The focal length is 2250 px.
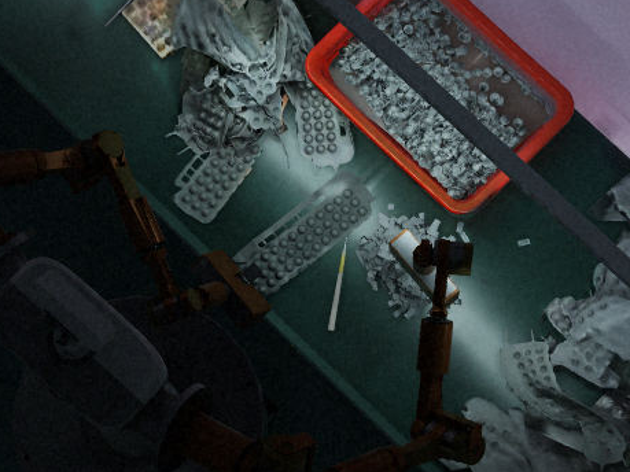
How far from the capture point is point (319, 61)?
4.431 metres

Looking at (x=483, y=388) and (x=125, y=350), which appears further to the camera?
(x=483, y=388)

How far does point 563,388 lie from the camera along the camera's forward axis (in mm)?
4412

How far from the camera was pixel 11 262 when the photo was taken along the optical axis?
3935 mm

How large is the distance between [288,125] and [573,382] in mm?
765

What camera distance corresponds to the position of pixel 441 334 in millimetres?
4081

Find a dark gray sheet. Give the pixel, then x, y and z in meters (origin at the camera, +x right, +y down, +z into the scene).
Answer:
[622,404], at (0.598, 0.327, 4.395)

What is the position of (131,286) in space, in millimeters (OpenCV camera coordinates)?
(-428, 117, 5244)

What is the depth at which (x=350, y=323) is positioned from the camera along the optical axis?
4455 mm

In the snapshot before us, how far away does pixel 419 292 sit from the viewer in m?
4.445

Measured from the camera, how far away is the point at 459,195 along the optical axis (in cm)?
437.8

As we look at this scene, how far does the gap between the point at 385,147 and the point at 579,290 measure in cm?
48.0

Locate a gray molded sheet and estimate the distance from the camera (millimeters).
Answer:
(330, 220), 4497 millimeters

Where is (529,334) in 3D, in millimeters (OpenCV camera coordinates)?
(421, 193, 4437)

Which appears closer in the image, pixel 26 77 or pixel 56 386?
pixel 56 386

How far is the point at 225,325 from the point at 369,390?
2.805 ft

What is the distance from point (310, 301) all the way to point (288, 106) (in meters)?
0.403

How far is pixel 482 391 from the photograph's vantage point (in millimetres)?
4417
